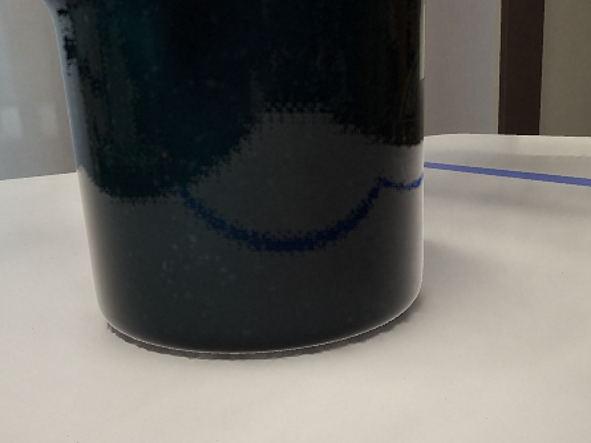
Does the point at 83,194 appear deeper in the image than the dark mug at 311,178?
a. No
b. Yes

b

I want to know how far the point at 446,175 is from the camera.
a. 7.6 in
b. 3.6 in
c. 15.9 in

c

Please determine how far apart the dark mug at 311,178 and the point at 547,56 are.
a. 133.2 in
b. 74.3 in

b

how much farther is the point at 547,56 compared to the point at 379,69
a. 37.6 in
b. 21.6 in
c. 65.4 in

c

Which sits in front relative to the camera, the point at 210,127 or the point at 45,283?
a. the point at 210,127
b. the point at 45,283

a

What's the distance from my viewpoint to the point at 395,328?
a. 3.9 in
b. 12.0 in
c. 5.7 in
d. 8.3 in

c

